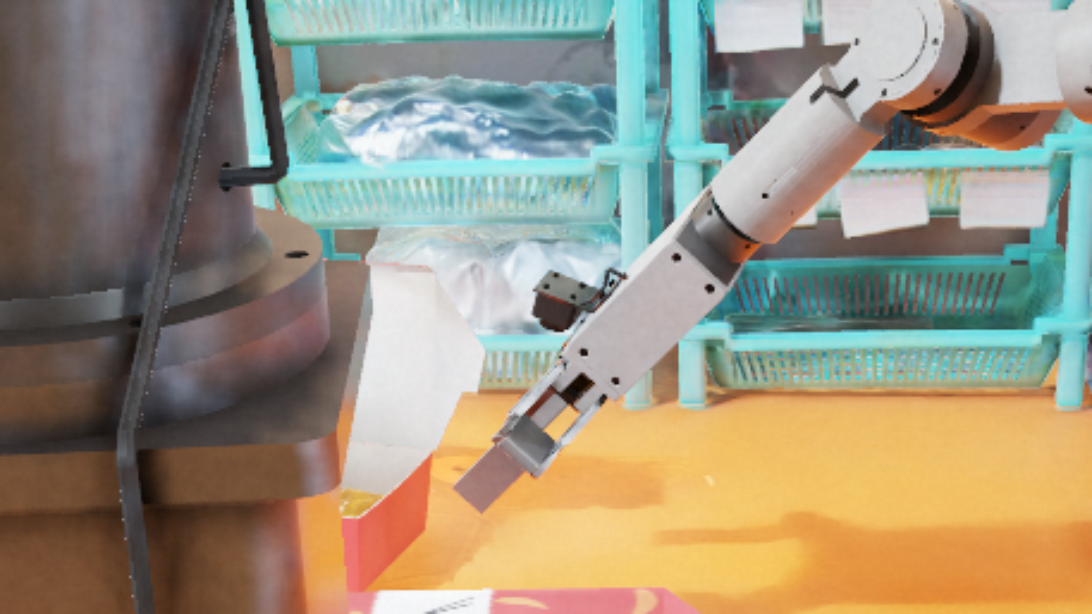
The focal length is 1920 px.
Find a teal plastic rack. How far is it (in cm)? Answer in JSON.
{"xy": [641, 139], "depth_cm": 136.7}
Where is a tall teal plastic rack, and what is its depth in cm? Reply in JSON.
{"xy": [696, 149], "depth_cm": 136.3}
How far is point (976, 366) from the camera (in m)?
1.464
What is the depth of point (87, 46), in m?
0.438
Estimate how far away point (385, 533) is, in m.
1.186
